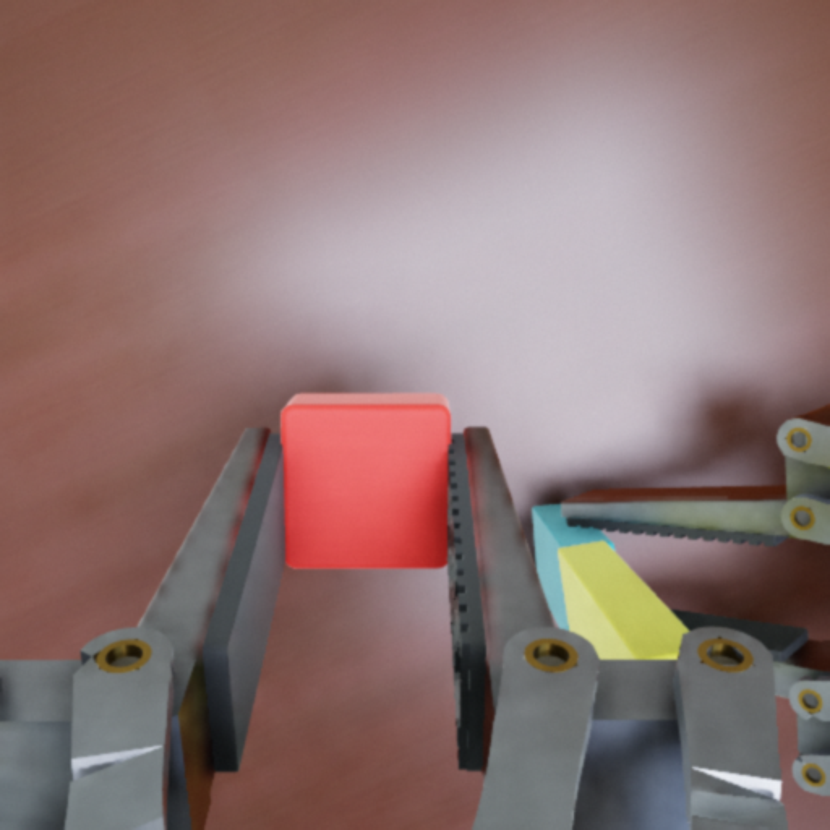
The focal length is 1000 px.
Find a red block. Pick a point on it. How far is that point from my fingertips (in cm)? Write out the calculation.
Where the fingertips would meet: at (367, 484), depth ≈ 18.2 cm
Red block: at (370, 500), depth ≈ 17.5 cm
Forward = object depth - fingertip depth = 17.5 - 18.2 = -0.7 cm
Right of the fingertips ≈ 0.1 cm
Down from the fingertips ≈ 0.2 cm
Total distance = √(forward² + right² + down²) = √((-0.7)² + 0.1² + 0.2²) = 0.7 cm
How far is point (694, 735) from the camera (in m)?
0.100
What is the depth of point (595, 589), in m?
0.228
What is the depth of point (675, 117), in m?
0.316
